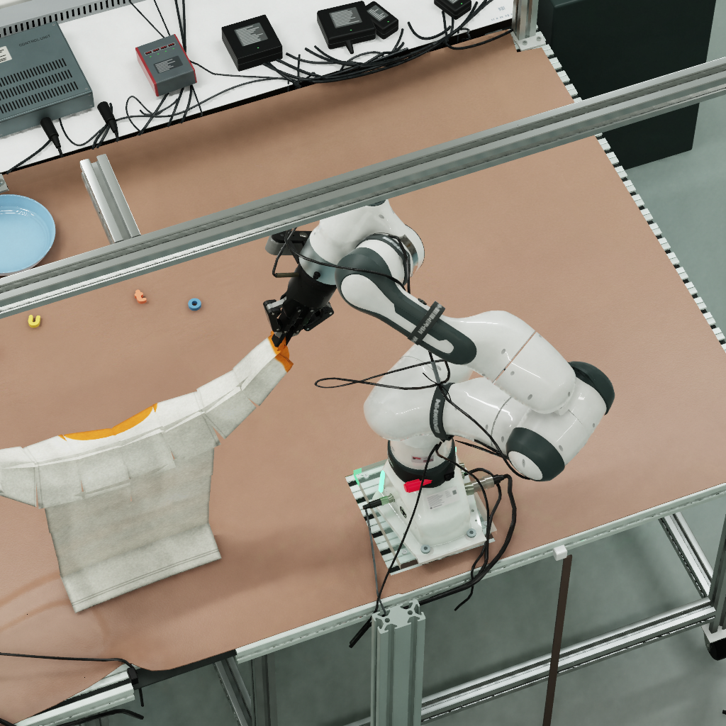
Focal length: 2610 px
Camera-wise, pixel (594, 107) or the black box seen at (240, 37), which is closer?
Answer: pixel (594, 107)
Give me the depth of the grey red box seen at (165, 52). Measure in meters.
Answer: about 5.40 m
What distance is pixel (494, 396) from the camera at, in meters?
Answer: about 4.39 m
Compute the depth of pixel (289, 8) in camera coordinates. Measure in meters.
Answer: about 5.54 m
